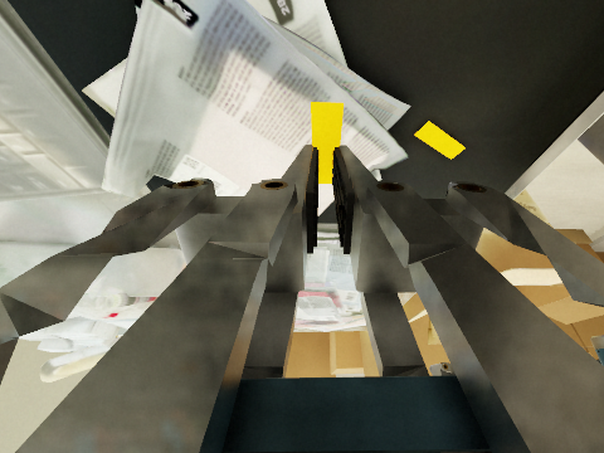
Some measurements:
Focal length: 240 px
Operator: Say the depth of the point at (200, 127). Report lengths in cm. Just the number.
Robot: 17.6
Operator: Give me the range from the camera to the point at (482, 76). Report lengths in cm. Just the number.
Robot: 15.5
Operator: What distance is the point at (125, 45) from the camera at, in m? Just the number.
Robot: 0.163
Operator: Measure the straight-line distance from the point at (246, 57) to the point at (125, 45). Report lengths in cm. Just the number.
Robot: 8.7
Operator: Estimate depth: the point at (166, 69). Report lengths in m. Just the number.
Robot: 0.145
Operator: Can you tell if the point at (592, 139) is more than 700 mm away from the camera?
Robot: no
